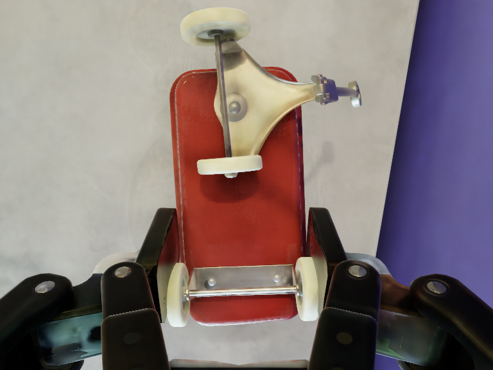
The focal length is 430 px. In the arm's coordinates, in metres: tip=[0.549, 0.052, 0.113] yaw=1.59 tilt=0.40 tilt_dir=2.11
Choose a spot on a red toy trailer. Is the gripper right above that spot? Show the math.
Red toy trailer: pixel (259, 116)
Spot straight below the gripper: (196, 191)
Gap right in the image ≈ 0.005 m
Gap up in the image ≈ 0.042 m
Image right, in the arm's axes = (cos(yaw), sin(yaw)) = (cos(1.59), sin(1.59)) = (-0.019, 1.000)
Image up, in the arm's axes = (-sin(yaw), cos(yaw)) = (-1.000, -0.019)
Move = gap right * image right + gap up * image up = 0.005 * (-0.019, 1.000) + 0.042 * (-1.000, -0.019) = (-0.042, 0.004) m
Goal = tip + move = (0.549, 0.052) + (-0.042, 0.004) = (0.507, 0.056) m
Length of the move = sqrt((-0.042)^2 + 0.004^2) = 0.042 m
Lined up (within 0.02 m)? 0.042 >= 0.02, so no
